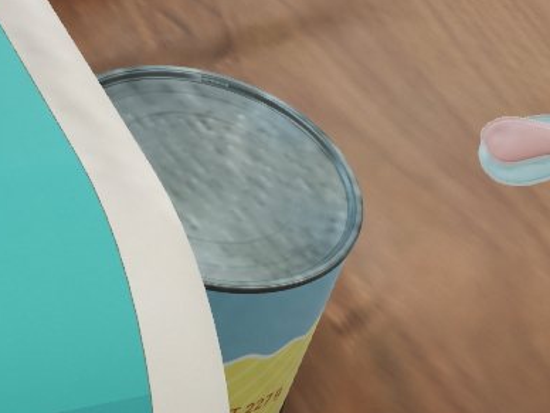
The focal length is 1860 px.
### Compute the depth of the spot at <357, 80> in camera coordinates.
0.496 m

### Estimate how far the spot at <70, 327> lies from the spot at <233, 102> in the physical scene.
0.198 m

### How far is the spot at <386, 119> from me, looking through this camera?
0.486 m

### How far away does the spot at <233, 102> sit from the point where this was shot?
0.382 m

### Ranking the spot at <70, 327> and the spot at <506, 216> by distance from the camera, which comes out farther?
the spot at <506, 216>

